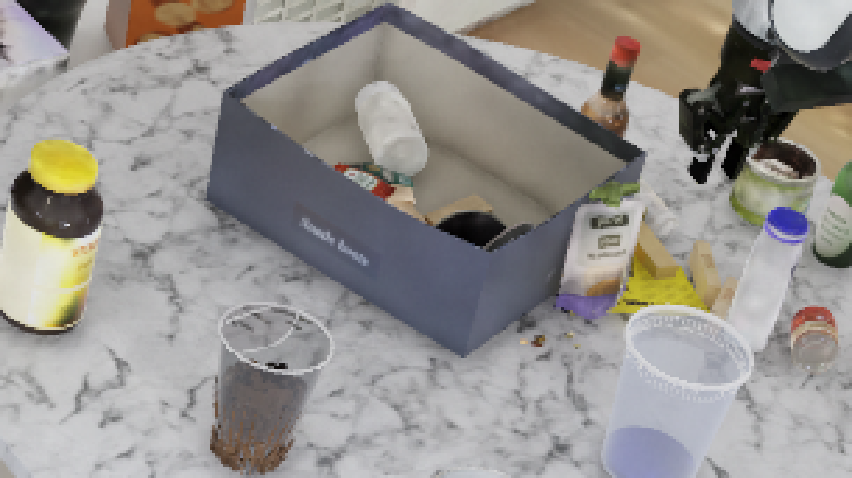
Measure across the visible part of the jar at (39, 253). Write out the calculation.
Physical size ~ 7.7 cm
Endpoints: (3, 246), (94, 264)
Size in the image = sqrt((94 - 3)**2 + (264 - 246)**2) = 93 px
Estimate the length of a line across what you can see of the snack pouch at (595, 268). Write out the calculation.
Physical size ~ 11.0 cm
Endpoints: (584, 318), (610, 207)
Size in the image = sqrt((610 - 584)**2 + (318 - 207)**2) = 114 px
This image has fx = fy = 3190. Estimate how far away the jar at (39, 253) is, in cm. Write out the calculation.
Distance from the camera = focal length * physical size / size in the image = 3190 * 7.7 / 93 = 264.1 cm
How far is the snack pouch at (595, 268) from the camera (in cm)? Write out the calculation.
Distance from the camera = focal length * physical size / size in the image = 3190 * 11.0 / 114 = 307.8 cm
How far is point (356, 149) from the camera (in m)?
3.086
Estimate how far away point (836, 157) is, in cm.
484.7
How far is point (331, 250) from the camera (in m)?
2.902
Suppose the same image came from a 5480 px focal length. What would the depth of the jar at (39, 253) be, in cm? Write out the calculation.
Distance from the camera = focal length * physical size / size in the image = 5480 * 7.7 / 93 = 453.7 cm
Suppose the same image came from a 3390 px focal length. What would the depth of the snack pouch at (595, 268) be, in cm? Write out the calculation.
Distance from the camera = focal length * physical size / size in the image = 3390 * 11.0 / 114 = 327.1 cm
